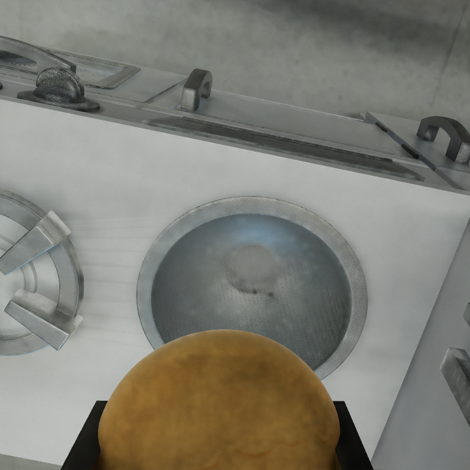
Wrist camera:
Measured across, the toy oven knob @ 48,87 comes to 1.3in.
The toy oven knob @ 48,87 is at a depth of 13.5in.
